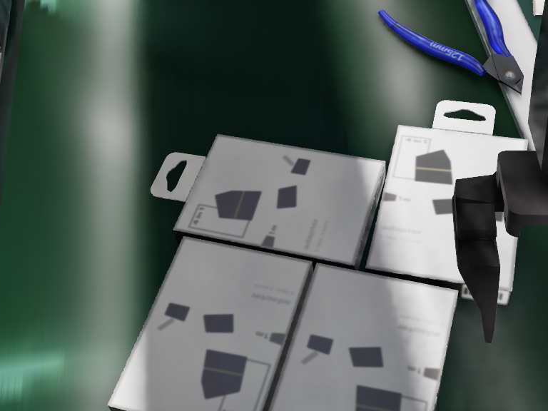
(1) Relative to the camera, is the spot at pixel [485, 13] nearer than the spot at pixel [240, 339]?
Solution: No
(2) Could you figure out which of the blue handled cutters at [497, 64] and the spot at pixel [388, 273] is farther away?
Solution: The blue handled cutters at [497, 64]
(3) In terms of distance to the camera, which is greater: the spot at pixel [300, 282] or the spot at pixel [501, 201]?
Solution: The spot at pixel [300, 282]
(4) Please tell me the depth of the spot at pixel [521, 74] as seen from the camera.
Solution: Roughly 660 mm
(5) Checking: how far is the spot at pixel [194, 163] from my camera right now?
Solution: Roughly 628 mm
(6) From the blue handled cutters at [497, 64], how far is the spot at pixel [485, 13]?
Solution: Roughly 59 mm
